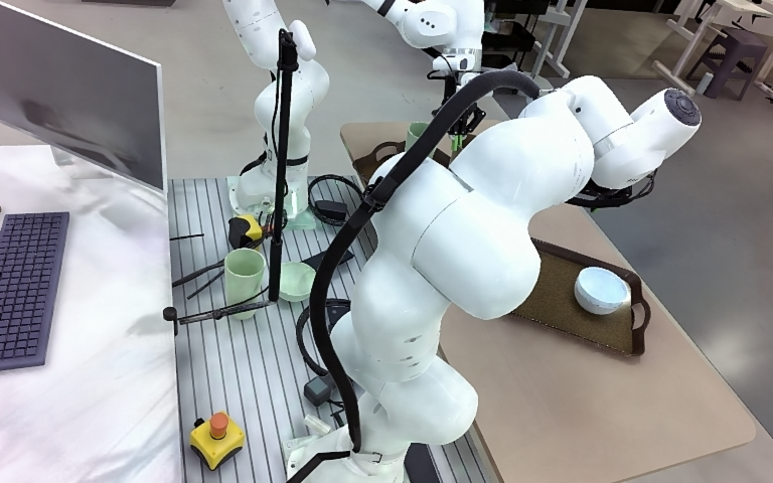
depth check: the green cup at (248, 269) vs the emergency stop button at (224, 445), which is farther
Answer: I'd go with the green cup.
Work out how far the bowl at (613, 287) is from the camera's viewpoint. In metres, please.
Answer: It's about 1.36 m away.
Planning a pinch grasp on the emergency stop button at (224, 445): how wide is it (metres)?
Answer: It measures about 0.09 m.
